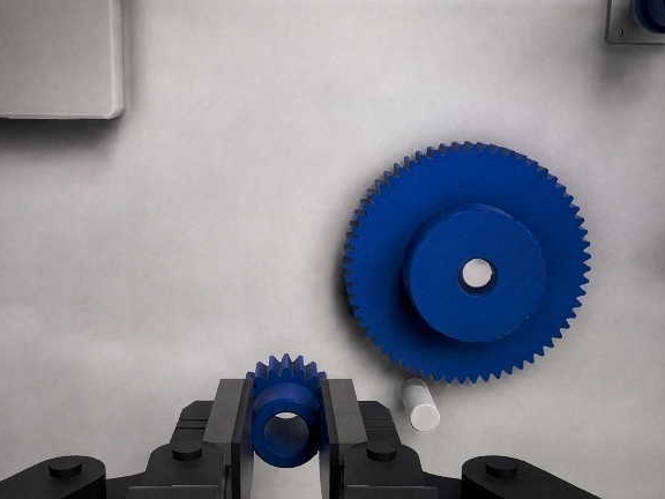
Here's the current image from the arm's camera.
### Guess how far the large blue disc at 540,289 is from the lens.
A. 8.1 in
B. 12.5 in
A

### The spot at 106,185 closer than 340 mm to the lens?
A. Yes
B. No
A

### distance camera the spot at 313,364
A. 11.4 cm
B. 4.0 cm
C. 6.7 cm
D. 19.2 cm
D

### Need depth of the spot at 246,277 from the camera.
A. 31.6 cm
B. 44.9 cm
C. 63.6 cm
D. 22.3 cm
D

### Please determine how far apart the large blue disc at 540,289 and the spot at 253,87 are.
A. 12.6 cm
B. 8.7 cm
B

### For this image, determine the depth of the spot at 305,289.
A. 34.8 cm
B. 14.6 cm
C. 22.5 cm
C

